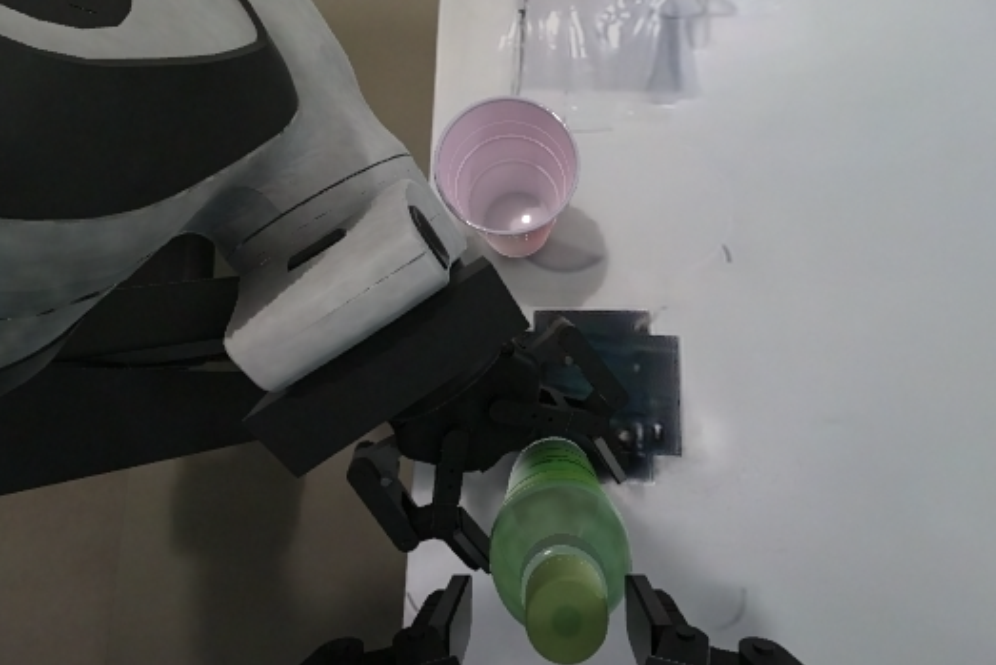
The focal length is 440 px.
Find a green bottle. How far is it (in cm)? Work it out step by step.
Position in the image: (537, 521)
Opposite edges: (489, 538), (622, 521)
Size in pixels = sqrt((622 - 489)**2 + (538 - 521)**2) = 134 px
Real size ~ 5.9 cm
Distance = focal length * real size / size in pixels = 440 * 5.9 / 134 = 19.4 cm
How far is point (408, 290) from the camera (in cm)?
12.5
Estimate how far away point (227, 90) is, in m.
0.107
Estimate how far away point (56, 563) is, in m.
1.077
